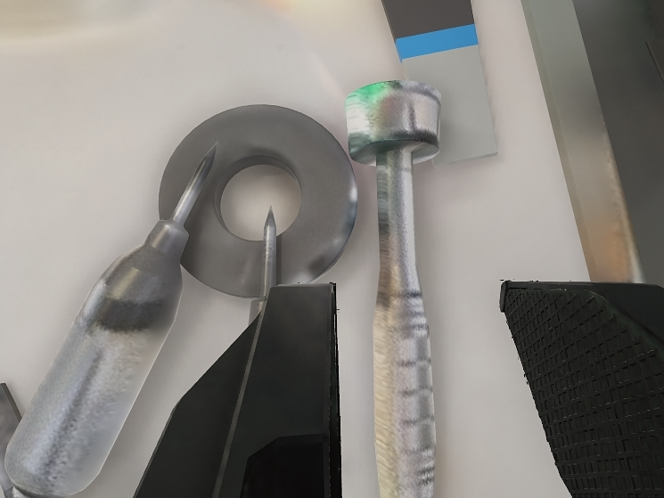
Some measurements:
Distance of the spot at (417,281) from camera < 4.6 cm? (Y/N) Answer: N.
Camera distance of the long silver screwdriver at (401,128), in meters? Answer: 0.108
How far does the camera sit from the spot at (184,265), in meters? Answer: 0.119
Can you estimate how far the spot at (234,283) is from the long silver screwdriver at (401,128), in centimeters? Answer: 5.3
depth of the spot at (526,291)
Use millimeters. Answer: 76
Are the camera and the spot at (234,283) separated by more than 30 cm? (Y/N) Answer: N.
